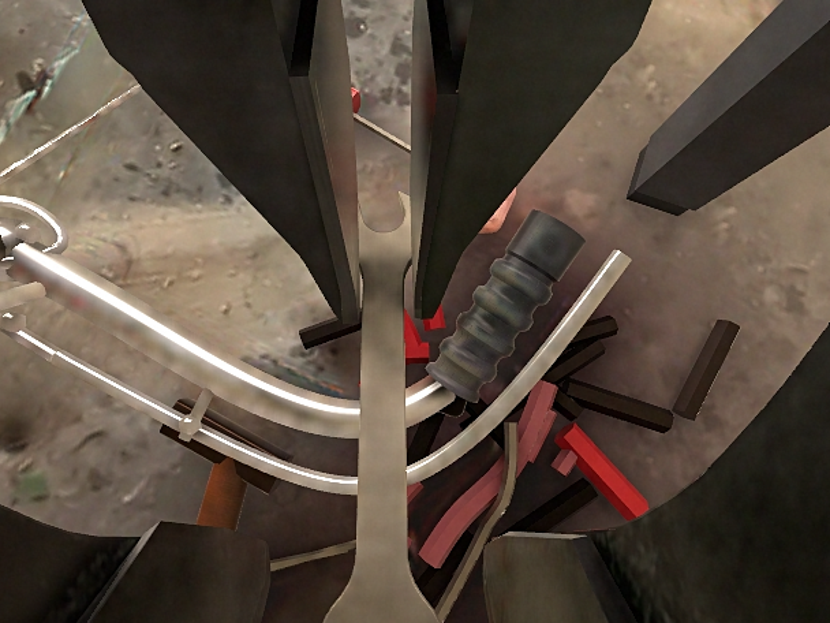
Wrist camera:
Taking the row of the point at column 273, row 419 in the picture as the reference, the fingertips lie below it.
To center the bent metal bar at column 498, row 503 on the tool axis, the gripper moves 6.5 centimetres right and 11.3 centimetres down.
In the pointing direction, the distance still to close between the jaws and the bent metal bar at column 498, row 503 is 15.5 centimetres.
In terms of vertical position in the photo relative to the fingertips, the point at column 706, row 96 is further up.
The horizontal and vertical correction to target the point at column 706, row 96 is 17.5 centimetres right and 10.7 centimetres up.
